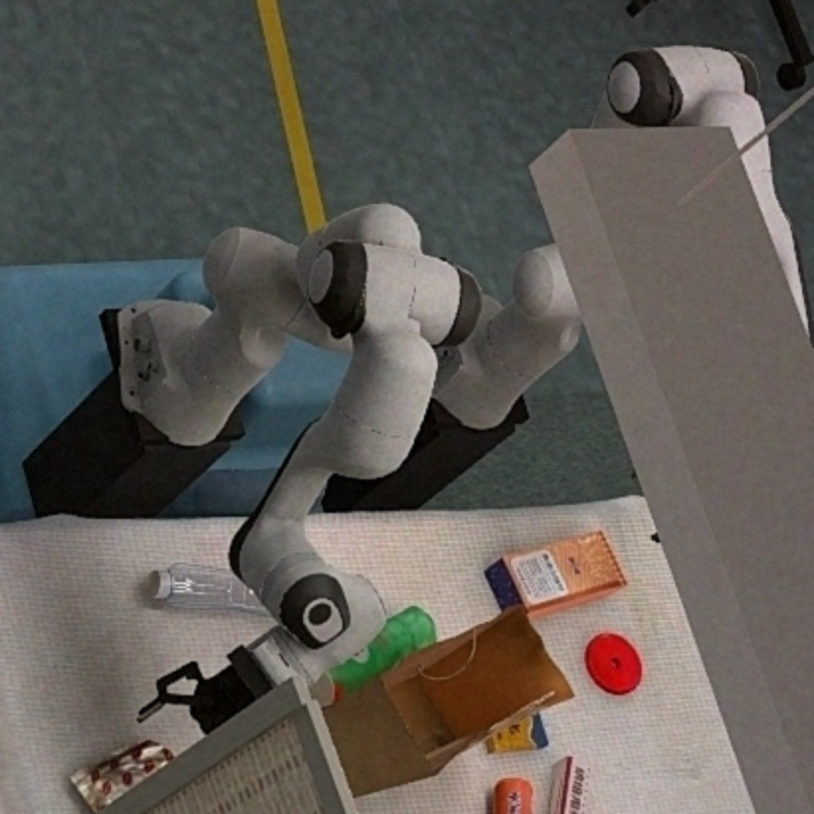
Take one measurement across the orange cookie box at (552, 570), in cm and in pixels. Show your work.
True size ≈ 9.9 cm
Endpoints: (545, 545), (565, 609)
Size in pixels = √((565 - 545)² + (609 - 545)²) = 67 px
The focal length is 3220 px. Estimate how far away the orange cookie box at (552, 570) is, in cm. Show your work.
Depth = focal length · true size / size in pixels = 3220 · 9.9 / 67 = 475.8 cm
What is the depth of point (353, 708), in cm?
420.1
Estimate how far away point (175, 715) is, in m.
4.30
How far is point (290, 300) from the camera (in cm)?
418.9
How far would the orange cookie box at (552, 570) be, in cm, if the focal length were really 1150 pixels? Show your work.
Depth = focal length · true size / size in pixels = 1150 · 9.9 / 67 = 169.9 cm
